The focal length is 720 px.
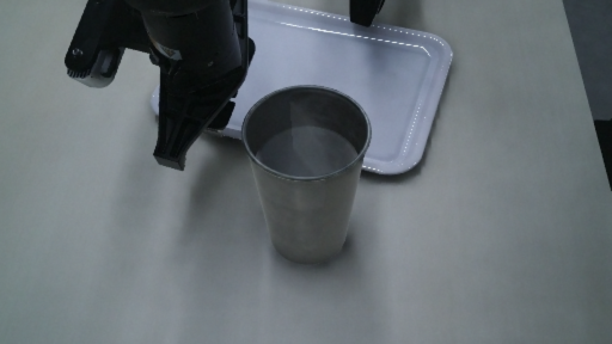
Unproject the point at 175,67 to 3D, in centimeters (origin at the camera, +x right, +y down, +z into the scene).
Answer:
(-8.6, -6.9, 47.6)

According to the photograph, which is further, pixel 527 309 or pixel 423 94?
pixel 423 94

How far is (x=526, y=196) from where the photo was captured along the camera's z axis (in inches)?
24.00

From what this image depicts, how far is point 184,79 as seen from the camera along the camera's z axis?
0.514m

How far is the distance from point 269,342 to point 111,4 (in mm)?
270

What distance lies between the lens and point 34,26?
76.2cm

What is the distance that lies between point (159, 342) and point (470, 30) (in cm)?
44.7

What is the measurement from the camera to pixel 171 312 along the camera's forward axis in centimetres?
54.3

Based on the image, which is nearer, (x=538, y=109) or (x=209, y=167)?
(x=209, y=167)

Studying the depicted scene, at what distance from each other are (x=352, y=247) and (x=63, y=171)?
0.861ft

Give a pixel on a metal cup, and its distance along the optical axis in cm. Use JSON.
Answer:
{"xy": [308, 215], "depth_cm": 50.3}

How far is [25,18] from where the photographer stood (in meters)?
0.771

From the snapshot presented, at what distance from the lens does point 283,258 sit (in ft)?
1.878

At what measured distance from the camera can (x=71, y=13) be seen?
2.543 ft

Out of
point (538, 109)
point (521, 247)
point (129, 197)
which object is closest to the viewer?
point (521, 247)

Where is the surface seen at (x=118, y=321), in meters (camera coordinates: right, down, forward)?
(-0.139, 0.112, 0.538)

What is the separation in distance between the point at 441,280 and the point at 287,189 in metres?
0.159

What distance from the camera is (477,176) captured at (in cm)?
62.4
